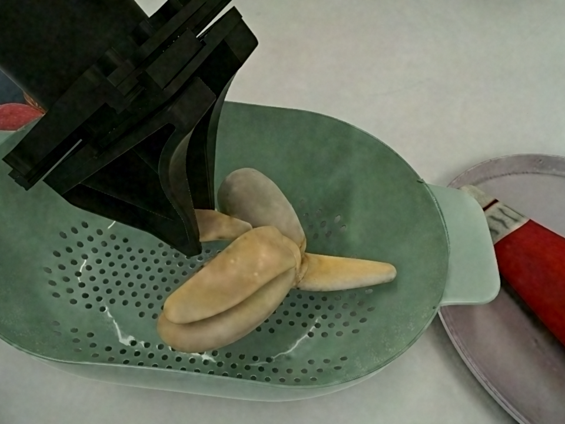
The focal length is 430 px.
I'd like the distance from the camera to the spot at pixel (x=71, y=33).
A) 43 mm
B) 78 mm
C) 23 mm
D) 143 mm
D) 143 mm
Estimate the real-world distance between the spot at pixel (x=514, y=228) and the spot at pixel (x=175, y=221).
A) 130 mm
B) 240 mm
B) 240 mm
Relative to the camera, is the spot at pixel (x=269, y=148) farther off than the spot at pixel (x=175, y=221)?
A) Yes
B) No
A) Yes
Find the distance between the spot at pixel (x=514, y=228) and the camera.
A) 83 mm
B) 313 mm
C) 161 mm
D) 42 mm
B) 313 mm
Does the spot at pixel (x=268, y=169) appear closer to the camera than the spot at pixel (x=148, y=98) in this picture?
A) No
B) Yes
A) No
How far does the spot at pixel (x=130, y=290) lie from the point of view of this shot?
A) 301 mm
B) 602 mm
A) 301 mm
